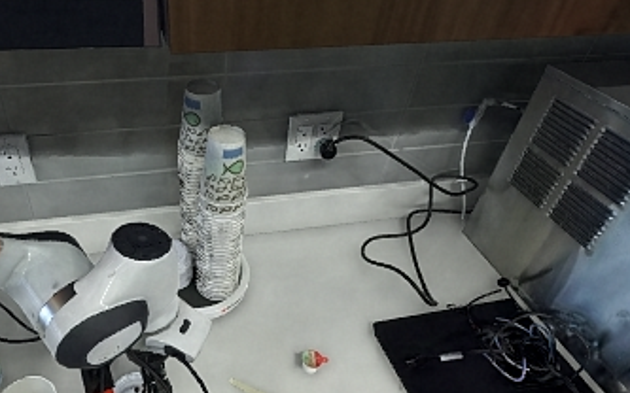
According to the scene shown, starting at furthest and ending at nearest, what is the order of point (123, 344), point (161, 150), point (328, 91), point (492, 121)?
point (492, 121) → point (328, 91) → point (161, 150) → point (123, 344)

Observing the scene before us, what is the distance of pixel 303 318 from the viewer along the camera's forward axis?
0.950 m

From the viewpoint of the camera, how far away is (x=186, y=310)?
602 mm

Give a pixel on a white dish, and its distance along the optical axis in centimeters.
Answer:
(127, 392), 74.5 centimeters

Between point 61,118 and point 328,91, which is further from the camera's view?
point 328,91

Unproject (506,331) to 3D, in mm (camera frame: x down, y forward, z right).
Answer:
(260, 980, 347)

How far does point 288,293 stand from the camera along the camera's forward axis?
3.252ft

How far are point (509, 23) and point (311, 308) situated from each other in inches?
24.86

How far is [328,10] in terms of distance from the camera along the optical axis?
467mm

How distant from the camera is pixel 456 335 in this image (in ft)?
3.192

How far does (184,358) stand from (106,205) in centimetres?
48.3

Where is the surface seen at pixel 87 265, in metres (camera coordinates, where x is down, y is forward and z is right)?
(0.083, 0.499, -0.271)

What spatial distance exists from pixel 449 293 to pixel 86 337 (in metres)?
0.828

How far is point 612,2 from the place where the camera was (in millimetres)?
600

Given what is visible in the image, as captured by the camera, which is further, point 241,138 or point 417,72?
point 417,72

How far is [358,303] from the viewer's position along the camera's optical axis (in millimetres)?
1011

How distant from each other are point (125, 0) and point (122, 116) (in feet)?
1.501

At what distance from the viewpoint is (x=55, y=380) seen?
2.392 feet
